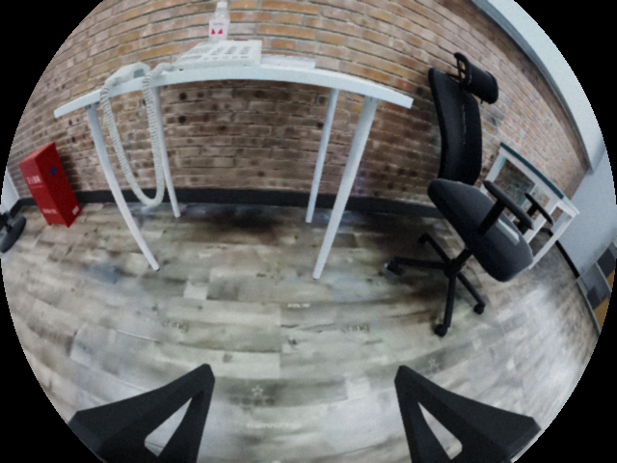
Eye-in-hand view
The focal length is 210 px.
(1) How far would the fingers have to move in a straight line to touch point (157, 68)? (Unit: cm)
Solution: ~43.4 centimeters.
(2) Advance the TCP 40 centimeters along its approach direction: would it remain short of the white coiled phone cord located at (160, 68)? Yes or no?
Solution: No.
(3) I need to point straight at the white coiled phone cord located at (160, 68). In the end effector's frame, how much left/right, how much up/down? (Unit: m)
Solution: 0.241 meters to the left, 0.312 meters up.
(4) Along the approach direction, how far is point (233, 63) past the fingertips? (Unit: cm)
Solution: ~26.5 centimeters.
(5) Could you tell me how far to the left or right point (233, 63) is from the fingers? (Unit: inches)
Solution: 5.2 inches to the left.
